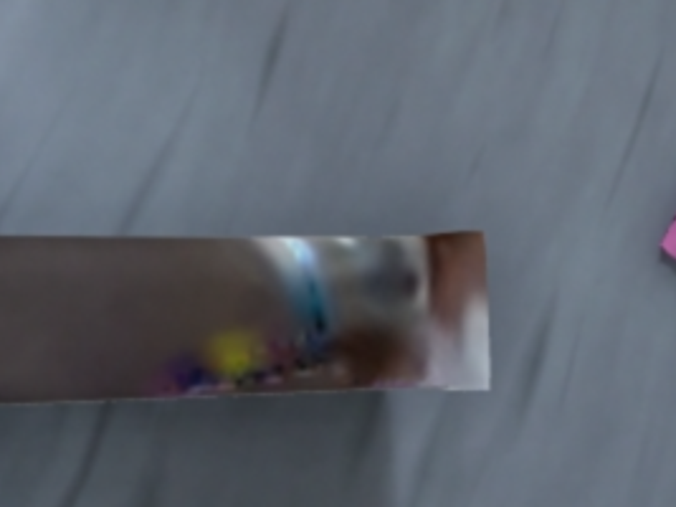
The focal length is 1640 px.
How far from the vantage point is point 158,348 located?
20.6 centimetres

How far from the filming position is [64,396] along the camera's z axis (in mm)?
203

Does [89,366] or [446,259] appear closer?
[89,366]

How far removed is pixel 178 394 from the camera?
0.685ft

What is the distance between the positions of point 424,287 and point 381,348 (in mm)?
11

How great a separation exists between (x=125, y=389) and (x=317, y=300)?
27mm

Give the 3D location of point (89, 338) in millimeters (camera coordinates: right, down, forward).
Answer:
(-30, 10, 203)

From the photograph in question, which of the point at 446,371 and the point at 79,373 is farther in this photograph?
the point at 446,371

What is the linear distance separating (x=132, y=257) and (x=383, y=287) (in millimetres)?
34

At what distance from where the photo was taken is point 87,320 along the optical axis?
203 mm

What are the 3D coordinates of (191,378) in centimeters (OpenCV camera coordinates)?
(-1.8, 1.6, 20.8)

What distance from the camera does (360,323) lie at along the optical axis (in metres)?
0.217

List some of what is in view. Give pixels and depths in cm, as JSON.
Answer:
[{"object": "dark brown stick packet", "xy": [236, 310], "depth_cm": 21.0}]

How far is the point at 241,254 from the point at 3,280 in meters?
0.030

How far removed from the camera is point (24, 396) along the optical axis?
0.661 feet

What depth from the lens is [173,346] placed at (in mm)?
207

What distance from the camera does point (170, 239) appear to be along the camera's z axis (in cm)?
21.0
